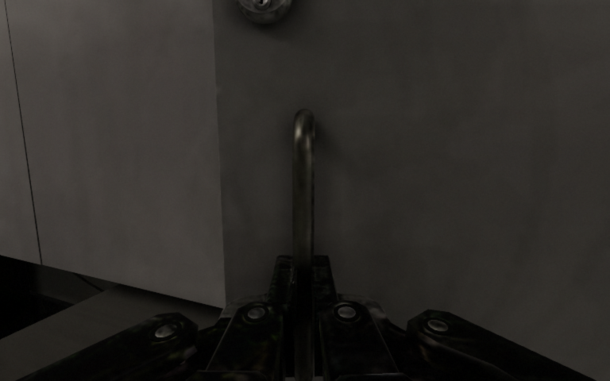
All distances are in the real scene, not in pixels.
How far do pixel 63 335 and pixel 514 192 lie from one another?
377mm

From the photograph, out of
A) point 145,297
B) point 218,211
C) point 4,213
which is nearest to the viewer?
point 218,211

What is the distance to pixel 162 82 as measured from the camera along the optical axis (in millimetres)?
283

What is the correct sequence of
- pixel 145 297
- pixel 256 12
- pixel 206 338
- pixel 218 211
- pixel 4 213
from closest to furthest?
pixel 206 338 < pixel 256 12 < pixel 218 211 < pixel 145 297 < pixel 4 213

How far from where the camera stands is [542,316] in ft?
0.41

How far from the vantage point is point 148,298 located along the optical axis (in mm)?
328

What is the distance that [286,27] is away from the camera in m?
0.11

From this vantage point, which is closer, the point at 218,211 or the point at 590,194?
the point at 590,194

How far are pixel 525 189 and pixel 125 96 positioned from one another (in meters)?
0.36

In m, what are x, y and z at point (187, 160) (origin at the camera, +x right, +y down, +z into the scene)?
(-0.122, -0.031, 0.284)

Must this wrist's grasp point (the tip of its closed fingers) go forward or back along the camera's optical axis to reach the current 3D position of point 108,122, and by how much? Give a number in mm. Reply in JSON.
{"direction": "forward", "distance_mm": 209}

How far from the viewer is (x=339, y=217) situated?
122 mm

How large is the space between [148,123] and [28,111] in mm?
218

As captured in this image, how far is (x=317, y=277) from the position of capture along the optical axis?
0.284ft

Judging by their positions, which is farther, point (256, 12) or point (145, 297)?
point (145, 297)

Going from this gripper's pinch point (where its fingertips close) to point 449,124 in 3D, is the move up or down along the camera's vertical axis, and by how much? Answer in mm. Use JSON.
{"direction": "up", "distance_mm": 62}

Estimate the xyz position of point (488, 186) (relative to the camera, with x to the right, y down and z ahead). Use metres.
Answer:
(0.078, -0.002, 0.118)

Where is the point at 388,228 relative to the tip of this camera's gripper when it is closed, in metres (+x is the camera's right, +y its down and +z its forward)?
(0.038, -0.018, 0.013)

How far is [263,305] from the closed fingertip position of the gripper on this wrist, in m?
0.04

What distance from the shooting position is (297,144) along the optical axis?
0.09 m

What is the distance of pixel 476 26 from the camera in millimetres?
109

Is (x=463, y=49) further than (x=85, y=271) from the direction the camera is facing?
No

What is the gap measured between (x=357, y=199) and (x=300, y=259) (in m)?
0.04

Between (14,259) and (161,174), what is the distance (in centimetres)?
107.9

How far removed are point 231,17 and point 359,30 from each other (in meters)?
0.05

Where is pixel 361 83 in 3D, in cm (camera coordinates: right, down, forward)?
(2.3, -4.4, 11.4)

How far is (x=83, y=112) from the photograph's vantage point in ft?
1.09
